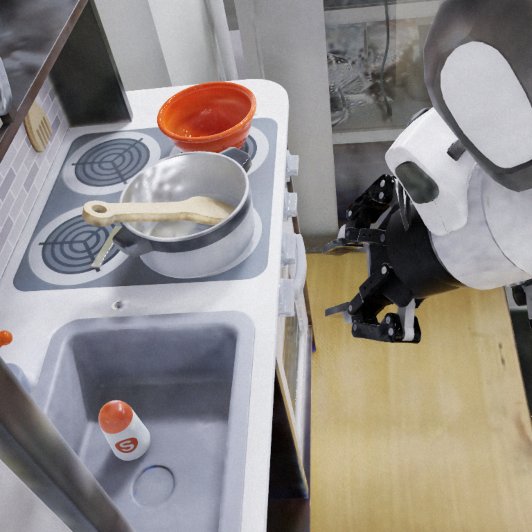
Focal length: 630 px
Estimate the real-world distance between the wooden spoon at pixel (171, 212) and the red bowl at pixel (219, 125). Reply in plain English.
The red bowl at pixel (219, 125) lies at a distance from the wooden spoon at pixel (171, 212) of about 19.8 cm.
What's the white shaker at pixel (131, 440)'s width? Reply in plain English.
To fit around the white shaker at pixel (131, 440), the fingers should spread 3.2 cm.
Calculate the distance from the white shaker at pixel (131, 440) to the flat bar at pixel (108, 244). Reply in plain English.
The white shaker at pixel (131, 440) and the flat bar at pixel (108, 244) sit about 20.6 cm from each other.
